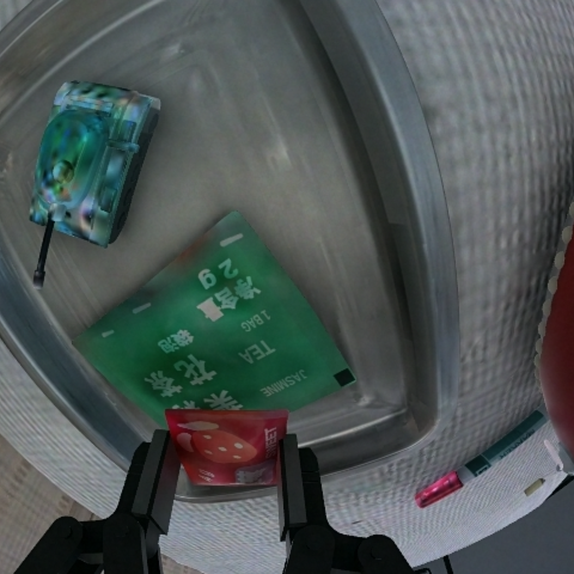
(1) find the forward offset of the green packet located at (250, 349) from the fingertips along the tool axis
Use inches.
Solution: ~1.1 in
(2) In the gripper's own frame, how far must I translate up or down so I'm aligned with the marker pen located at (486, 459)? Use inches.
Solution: 3.7 in down
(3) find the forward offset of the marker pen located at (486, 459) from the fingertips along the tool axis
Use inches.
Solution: ~0.9 in
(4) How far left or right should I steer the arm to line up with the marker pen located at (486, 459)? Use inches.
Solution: 7.7 in to the right
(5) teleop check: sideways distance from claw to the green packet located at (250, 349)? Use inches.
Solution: 0.4 in to the right
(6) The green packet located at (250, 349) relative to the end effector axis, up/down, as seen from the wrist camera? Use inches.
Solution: 1.2 in up
